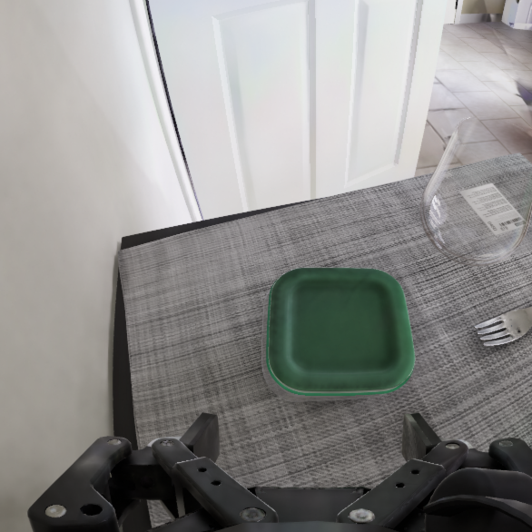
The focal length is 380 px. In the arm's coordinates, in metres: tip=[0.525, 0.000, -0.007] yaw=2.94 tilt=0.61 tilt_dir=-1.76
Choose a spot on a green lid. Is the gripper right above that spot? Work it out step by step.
Green lid: at (310, 328)
Where the gripper would land: (312, 444)
Error right in the image ≈ -0.001 m
Error up in the image ≈ 0.064 m
Image right, in the arm's axes = (cos(yaw), sin(yaw)) = (cos(2.94), sin(2.94)) = (-0.980, 0.200)
Image up, in the arm's axes = (-sin(yaw), cos(yaw)) = (-0.200, -0.980)
Move = error right × image right + error up × image up = -0.001 × (-0.980, 0.200) + 0.064 × (-0.200, -0.980) = (-0.012, -0.063) m
New position = tip + move = (0.525, 0.000) + (-0.012, -0.063) = (0.513, -0.063) m
Length of the move = √((-0.012)² + (-0.063)²) = 0.064 m
Lined up (within 0.02 m)? 0.064 ≥ 0.02, so no
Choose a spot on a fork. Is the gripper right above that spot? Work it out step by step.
Fork: at (519, 320)
Where the gripper would land: (312, 444)
Error right in the image ≈ 0.160 m
Error up in the image ≈ 0.080 m
Image right, in the arm's axes = (cos(yaw), sin(yaw)) = (cos(2.94), sin(2.94)) = (-0.980, 0.200)
Image up, in the arm's axes = (-sin(yaw), cos(yaw)) = (-0.200, -0.980)
Move = error right × image right + error up × image up = 0.160 × (-0.980, 0.200) + 0.080 × (-0.200, -0.980) = (-0.173, -0.046) m
New position = tip + move = (0.525, 0.000) + (-0.173, -0.046) = (0.352, -0.046) m
Length of the move = √((-0.173)² + (-0.046)²) = 0.179 m
Lined up (within 0.02 m)? 0.179 ≥ 0.02, so no
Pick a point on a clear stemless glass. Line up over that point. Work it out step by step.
Clear stemless glass: at (487, 178)
Where the gripper would land: (312, 444)
Error right in the image ≈ 0.113 m
Error up in the image ≈ 0.132 m
Image right, in the arm's axes = (cos(yaw), sin(yaw)) = (cos(2.94), sin(2.94)) = (-0.980, 0.200)
Image up, in the arm's axes = (-sin(yaw), cos(yaw)) = (-0.200, -0.980)
Move = error right × image right + error up × image up = 0.113 × (-0.980, 0.200) + 0.132 × (-0.200, -0.980) = (-0.137, -0.107) m
New position = tip + move = (0.525, 0.000) + (-0.137, -0.107) = (0.388, -0.107) m
Length of the move = √((-0.137)² + (-0.107)²) = 0.174 m
Already lined up (within 0.02 m)? 0.174 ≥ 0.02, so no
